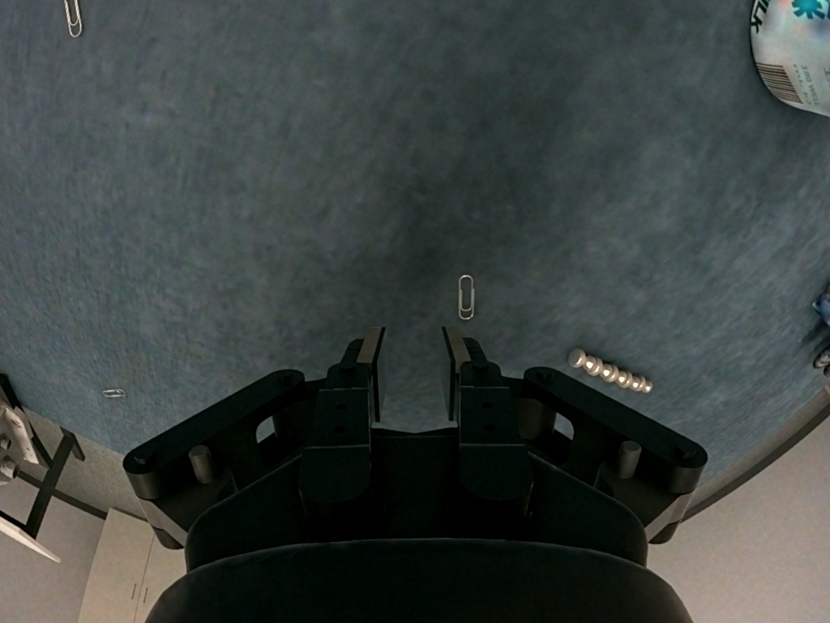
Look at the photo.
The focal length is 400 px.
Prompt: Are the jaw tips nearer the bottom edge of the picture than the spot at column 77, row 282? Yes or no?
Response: yes

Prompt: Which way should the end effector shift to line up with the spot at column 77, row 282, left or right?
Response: left

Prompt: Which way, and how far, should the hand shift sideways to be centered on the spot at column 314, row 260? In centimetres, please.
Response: left: 4.6 cm

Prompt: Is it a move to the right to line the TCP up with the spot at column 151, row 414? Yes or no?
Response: no

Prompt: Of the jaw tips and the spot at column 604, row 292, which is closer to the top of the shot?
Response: the spot at column 604, row 292

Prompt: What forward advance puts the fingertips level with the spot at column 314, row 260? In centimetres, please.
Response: 3.8 cm

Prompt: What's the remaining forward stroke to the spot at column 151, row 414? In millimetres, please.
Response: 89 mm

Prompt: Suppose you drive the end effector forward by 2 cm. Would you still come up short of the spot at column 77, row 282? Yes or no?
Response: yes

